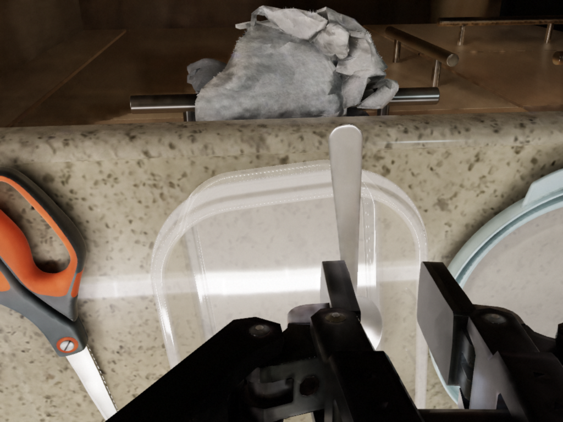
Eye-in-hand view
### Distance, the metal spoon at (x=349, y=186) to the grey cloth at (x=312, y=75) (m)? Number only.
0.137

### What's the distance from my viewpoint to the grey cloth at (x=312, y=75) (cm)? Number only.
34.0

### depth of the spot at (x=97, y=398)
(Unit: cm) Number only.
34.1

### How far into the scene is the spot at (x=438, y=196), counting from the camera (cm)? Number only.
30.6

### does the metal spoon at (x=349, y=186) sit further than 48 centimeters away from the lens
no

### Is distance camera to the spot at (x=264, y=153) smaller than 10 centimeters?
no

